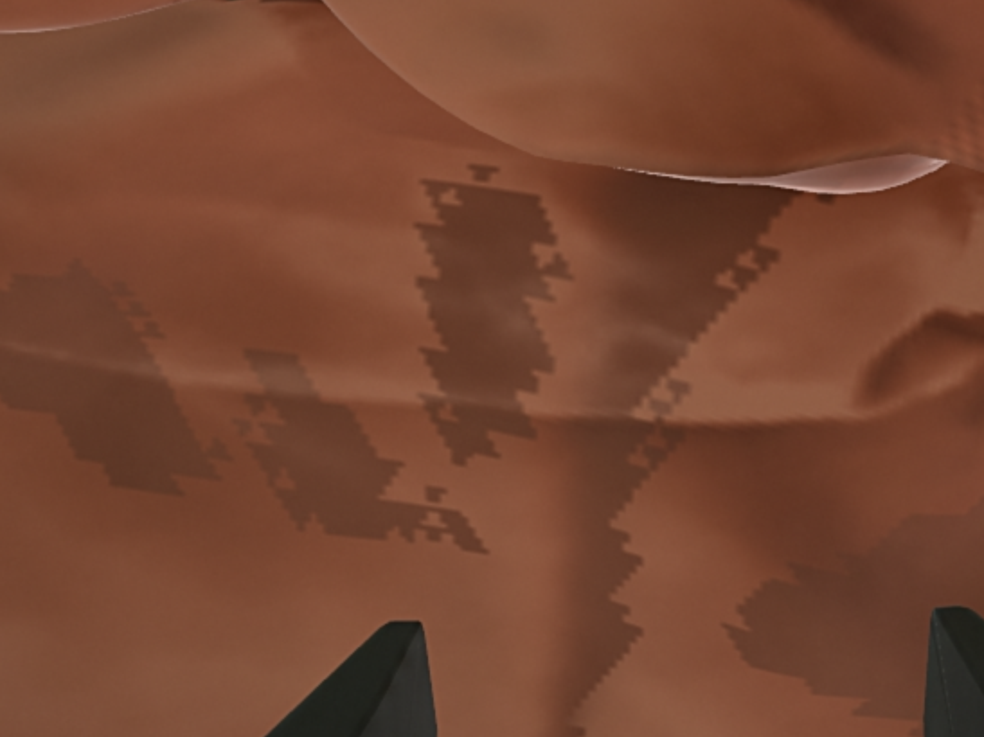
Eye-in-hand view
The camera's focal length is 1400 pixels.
Is pixel x=945, y=450 at a distance of less than 7 centimetres from the tips of the gripper fingers? (Y/N) Answer: N.
How far is pixel x=402, y=355 displaced sideways from the gripper fingers? Measure in cm. Answer: Laterally, pixel x=402, y=355 lies away from the gripper tips by 5 centimetres to the left.
